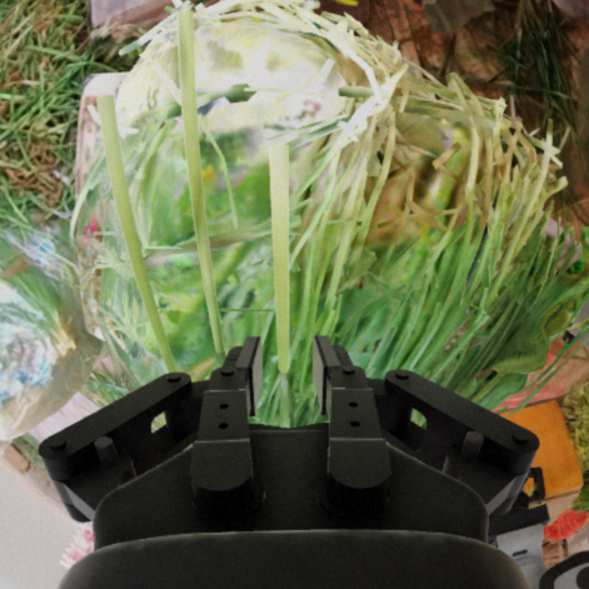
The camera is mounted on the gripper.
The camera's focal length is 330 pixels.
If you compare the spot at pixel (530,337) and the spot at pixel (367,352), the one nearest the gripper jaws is the spot at pixel (367,352).
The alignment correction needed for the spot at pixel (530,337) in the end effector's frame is 245 millimetres right and 39 millimetres down.
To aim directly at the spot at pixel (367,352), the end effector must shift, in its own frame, down.
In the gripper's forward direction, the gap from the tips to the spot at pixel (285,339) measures 9 millimetres.
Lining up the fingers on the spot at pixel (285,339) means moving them 1 millimetre to the left and 7 millimetres up.
